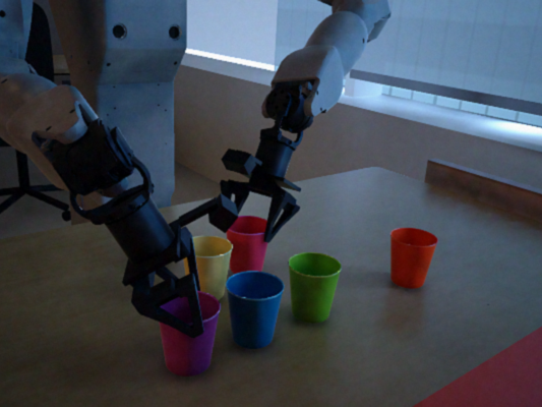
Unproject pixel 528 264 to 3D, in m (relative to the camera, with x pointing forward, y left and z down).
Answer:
(1.004, -0.474, 0.111)

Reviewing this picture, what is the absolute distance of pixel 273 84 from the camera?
0.937 meters

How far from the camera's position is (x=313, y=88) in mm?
891

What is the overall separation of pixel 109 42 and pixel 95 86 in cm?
11.4

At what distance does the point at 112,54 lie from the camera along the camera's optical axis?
3.507ft

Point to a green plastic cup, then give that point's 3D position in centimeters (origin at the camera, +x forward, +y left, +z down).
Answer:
(311, 300), at (75.5, -5.6, 13.4)

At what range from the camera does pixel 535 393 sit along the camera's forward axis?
0.069 meters

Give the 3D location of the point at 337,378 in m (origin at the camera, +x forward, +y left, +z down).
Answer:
(0.666, -0.081, 0.213)

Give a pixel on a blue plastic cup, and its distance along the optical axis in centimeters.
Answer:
(250, 325), 68.9 centimeters

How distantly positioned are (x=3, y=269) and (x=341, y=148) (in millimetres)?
2047

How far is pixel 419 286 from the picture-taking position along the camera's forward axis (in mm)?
889

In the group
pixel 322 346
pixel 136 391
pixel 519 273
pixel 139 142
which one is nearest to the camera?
pixel 136 391

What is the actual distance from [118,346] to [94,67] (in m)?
0.631

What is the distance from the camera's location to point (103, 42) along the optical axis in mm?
1048

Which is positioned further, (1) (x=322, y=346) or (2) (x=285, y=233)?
(2) (x=285, y=233)

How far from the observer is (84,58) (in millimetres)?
1136

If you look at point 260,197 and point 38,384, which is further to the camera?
point 260,197

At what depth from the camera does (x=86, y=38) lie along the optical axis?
1107 mm

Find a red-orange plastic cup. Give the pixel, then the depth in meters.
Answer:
[407,241], 0.924 meters

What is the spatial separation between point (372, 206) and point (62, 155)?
2.740 feet
